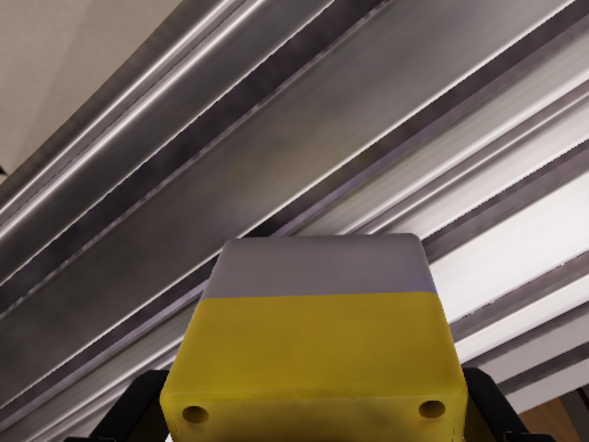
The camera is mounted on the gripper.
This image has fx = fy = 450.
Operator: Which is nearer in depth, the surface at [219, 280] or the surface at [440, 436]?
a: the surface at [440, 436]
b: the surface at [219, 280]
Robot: a: the surface at [440, 436]
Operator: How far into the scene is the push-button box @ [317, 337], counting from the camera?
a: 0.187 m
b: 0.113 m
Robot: b: 0.113 m
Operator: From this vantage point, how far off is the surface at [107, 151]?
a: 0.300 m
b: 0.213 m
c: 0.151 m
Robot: c: 0.151 m
